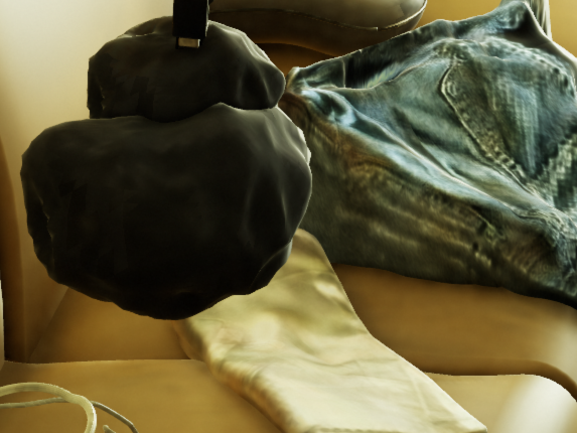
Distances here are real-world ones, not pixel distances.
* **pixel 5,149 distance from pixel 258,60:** 0.35 metres
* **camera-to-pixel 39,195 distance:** 3.13 metres
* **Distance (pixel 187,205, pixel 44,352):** 0.53 metres
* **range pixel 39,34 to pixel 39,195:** 0.43 metres
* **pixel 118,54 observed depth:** 3.17 metres
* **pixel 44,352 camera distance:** 3.57 metres
